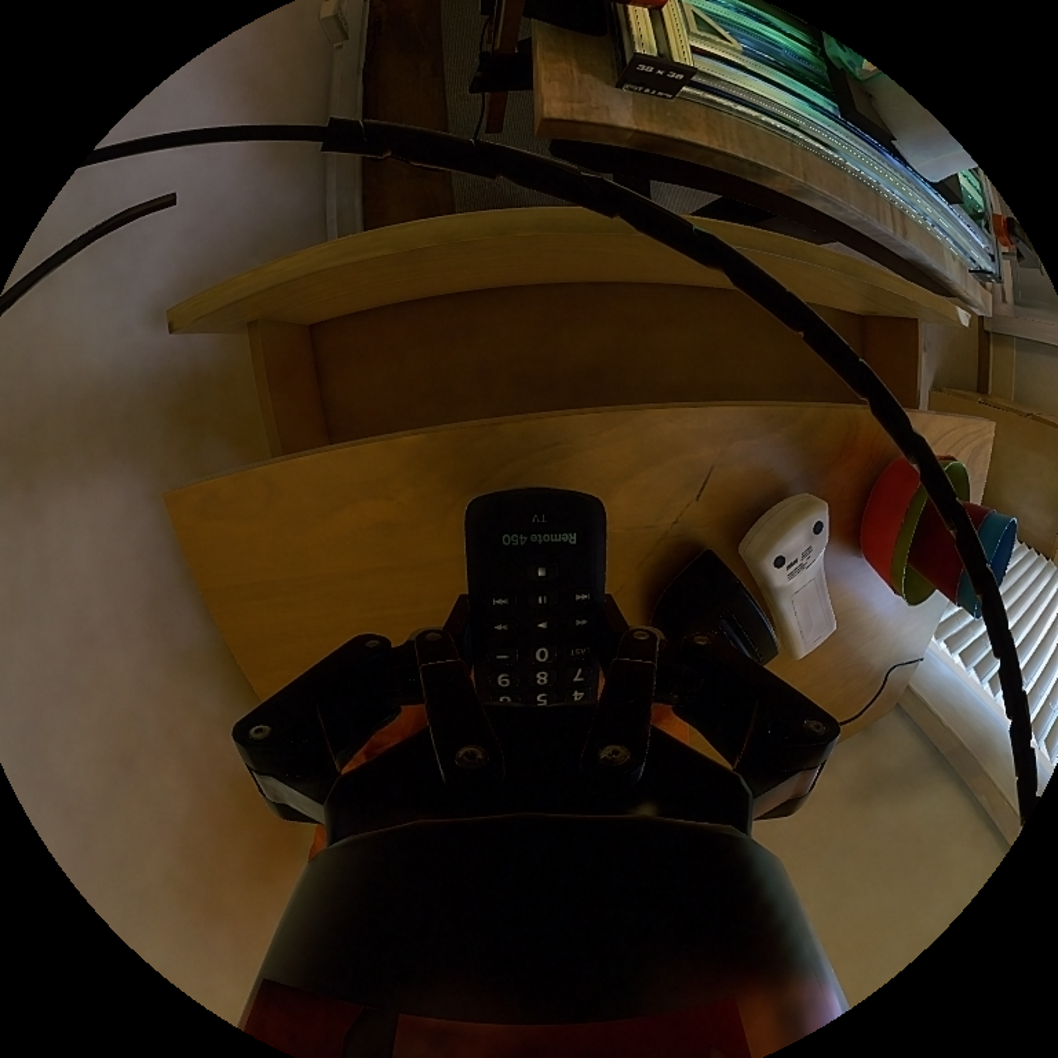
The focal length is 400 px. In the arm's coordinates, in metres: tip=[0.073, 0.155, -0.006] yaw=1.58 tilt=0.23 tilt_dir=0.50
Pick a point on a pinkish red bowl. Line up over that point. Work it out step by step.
Pinkish red bowl: at (894, 482)
Going straight down, the gripper lands at: (522, 552)
Gap right in the picture: about 0.266 m
Gap up in the picture: about 0.051 m
Picture right, in the arm's axes = (cos(yaw), sin(yaw)) = (cos(1.58), sin(1.58)) = (-0.009, 1.000)
Picture up, in the arm's axes = (-sin(yaw), cos(yaw)) = (-1.000, -0.009)
Move = gap right * picture right + gap up * picture up = 0.266 * (-0.009, 1.000) + 0.051 * (-1.000, -0.009) = (-0.053, 0.266) m
Goal = tip + move = (0.073, 0.155) + (-0.053, 0.266) = (0.020, 0.421) m
Length of the move = sqrt((-0.053)^2 + 0.266^2) = 0.271 m
Already lined up (within 0.02 m)? 0.271 >= 0.02, so no
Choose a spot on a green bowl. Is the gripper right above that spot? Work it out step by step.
Green bowl: at (909, 593)
Going straight down, the gripper lands at: (522, 552)
Gap right in the picture: about 0.314 m
Gap up in the picture: about -0.035 m
Picture right, in the arm's axes = (cos(yaw), sin(yaw)) = (cos(1.58), sin(1.58)) = (-0.009, 1.000)
Picture up, in the arm's axes = (-sin(yaw), cos(yaw)) = (-1.000, -0.009)
Move = gap right * picture right + gap up * picture up = 0.314 * (-0.009, 1.000) + (-0.035) * (-1.000, -0.009) = (0.032, 0.314) m
Goal = tip + move = (0.073, 0.155) + (0.032, 0.314) = (0.105, 0.469) m
Length of the move = sqrt(0.032^2 + 0.314^2) = 0.316 m
Lined up (within 0.02 m)? 0.316 >= 0.02, so no
